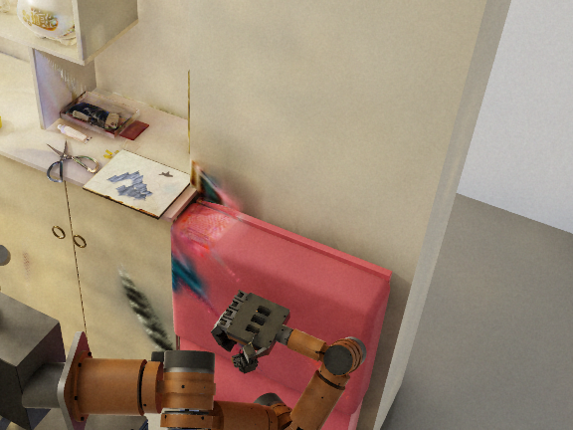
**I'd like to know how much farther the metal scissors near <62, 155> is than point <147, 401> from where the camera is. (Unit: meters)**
about 0.54 metres

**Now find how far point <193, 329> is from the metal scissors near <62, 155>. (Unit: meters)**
about 0.66 metres

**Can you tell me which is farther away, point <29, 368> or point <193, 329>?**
point <193, 329>

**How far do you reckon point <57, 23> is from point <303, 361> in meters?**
about 1.17 metres

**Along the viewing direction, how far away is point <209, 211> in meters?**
about 2.38 metres

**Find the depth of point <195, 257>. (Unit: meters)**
about 2.35 metres

